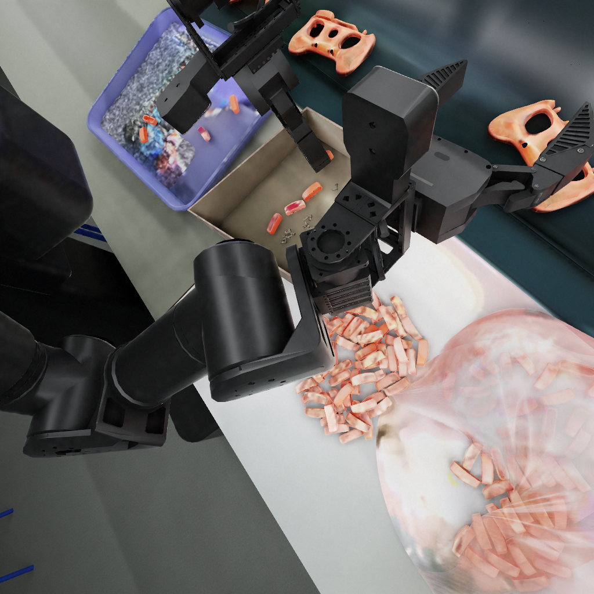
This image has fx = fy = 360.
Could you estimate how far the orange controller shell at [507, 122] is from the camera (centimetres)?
45.4 centimeters
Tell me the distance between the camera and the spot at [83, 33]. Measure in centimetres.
92.3 centimeters
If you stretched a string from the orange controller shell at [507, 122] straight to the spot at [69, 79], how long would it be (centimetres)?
99.3 centimeters
